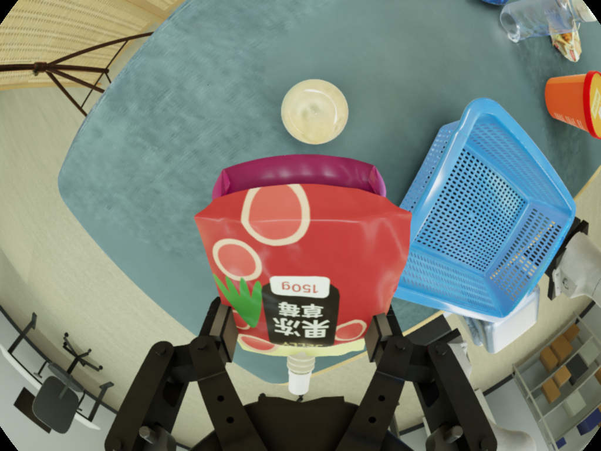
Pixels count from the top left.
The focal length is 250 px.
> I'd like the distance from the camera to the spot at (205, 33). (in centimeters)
24.6 cm
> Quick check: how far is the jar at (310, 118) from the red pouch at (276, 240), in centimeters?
16.8 cm
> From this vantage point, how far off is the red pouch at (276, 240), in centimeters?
8.9 cm
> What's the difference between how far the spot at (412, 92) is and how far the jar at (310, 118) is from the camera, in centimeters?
6.5 cm
